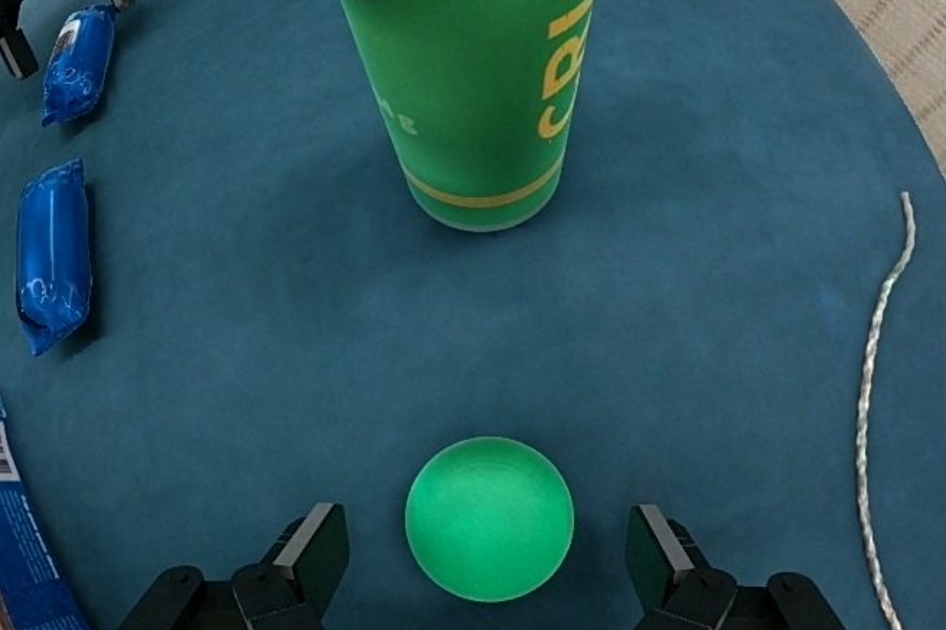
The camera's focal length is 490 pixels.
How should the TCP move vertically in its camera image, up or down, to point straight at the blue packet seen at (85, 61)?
up

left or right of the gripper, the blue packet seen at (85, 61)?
left

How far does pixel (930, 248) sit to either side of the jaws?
right: 23.4 cm

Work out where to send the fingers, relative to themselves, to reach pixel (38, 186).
left: 22.5 cm, up: 13.1 cm and forward: 3.5 cm

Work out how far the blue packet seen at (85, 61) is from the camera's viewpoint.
about 18.4 cm

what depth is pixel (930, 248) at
about 18.9 cm

